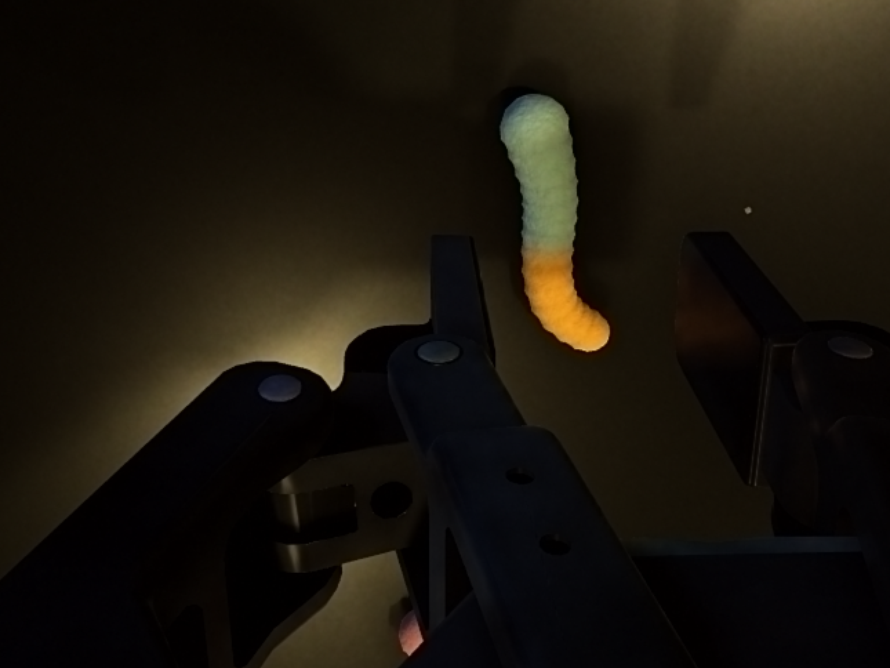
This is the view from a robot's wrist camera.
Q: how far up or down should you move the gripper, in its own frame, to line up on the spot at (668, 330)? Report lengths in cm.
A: Move the gripper 2.9 cm down.
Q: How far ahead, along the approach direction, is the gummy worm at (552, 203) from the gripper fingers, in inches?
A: Around 1.1 in to go.
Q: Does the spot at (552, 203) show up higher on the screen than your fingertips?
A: Yes.
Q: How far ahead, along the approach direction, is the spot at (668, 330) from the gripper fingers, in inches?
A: Around 1.5 in to go.
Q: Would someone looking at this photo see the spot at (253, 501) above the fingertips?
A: No.
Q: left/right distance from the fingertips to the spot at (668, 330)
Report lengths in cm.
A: Close to 2.8 cm to the right.
